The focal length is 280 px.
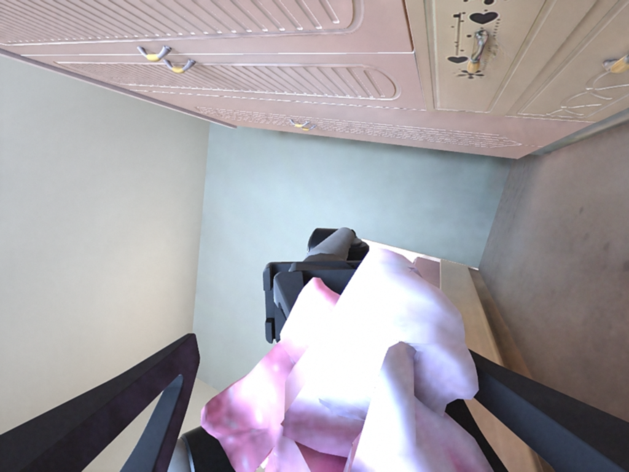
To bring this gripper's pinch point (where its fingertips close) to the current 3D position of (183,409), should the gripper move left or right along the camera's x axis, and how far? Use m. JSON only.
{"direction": "left", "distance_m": 0.044}

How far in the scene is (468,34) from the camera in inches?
16.32

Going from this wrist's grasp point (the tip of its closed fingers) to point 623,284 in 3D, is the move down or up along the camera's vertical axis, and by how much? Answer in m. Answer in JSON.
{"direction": "down", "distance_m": 0.063}

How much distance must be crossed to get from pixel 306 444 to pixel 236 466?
0.052 m

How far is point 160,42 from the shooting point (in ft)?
2.175

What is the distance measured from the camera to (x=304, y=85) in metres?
0.809

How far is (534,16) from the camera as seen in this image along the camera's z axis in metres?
0.352

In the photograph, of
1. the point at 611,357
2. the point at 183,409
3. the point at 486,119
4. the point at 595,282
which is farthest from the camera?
the point at 486,119

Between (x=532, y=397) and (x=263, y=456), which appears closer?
(x=532, y=397)

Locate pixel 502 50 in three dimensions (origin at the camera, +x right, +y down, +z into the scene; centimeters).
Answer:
(30.1, -29.7, 44.0)

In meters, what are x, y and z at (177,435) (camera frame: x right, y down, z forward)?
(-0.046, 0.067, 0.093)

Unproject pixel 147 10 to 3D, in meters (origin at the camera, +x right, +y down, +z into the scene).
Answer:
(-0.312, -0.421, 0.514)

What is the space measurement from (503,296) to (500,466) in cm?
159.9

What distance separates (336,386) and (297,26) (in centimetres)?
57.7

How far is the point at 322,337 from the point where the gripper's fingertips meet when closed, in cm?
4.9

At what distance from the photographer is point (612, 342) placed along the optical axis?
1.949ft

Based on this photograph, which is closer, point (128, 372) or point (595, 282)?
point (128, 372)

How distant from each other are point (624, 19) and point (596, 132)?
74.9cm

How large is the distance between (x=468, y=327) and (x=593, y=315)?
1.622ft

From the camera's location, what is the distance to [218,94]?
1137mm

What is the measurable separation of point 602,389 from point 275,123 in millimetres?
1705

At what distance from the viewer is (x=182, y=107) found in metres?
1.686

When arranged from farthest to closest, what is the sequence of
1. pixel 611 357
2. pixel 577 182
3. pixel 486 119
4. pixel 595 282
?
pixel 577 182, pixel 486 119, pixel 595 282, pixel 611 357

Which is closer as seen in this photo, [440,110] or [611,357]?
[611,357]

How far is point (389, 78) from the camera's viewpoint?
0.642 metres

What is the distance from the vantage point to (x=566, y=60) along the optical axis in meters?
0.447

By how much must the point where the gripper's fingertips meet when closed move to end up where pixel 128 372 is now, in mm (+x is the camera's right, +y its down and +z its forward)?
(-49, -6, -36)
